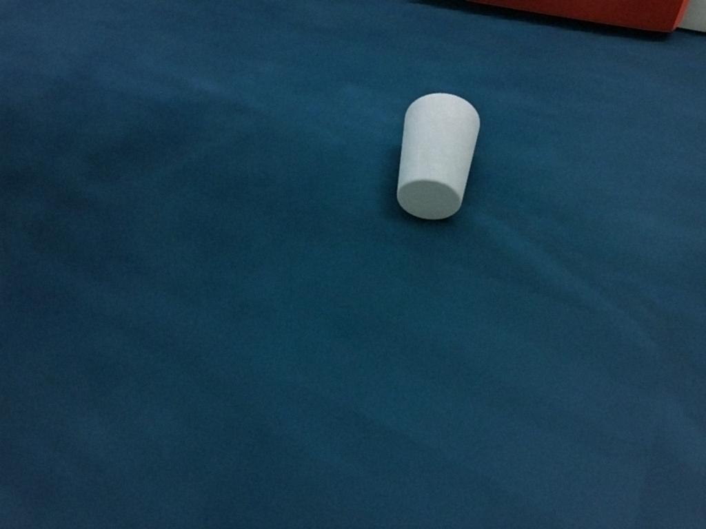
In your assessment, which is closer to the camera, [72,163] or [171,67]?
[72,163]

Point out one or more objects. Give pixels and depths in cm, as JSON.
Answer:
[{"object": "white tapered stopper", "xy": [452, 137], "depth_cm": 14.5}]

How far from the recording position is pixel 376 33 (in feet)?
0.673

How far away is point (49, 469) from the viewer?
0.388 feet

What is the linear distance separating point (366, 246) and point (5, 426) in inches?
3.47

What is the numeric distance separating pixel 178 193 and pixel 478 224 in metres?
0.081

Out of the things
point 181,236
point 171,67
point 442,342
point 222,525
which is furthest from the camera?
point 171,67

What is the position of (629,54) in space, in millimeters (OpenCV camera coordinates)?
(87, -66, 188)

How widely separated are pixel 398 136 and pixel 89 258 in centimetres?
9.0

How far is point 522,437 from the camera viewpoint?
116 millimetres

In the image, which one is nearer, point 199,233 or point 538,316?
point 538,316

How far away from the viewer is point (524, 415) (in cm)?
11.8

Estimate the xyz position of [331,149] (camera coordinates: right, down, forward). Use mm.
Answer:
(-6, -33, 170)

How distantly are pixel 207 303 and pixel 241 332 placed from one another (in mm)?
12

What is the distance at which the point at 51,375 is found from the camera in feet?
0.431

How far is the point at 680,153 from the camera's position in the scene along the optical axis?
159 mm

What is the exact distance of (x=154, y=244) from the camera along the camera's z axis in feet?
0.502

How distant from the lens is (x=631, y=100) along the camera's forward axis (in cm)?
17.4
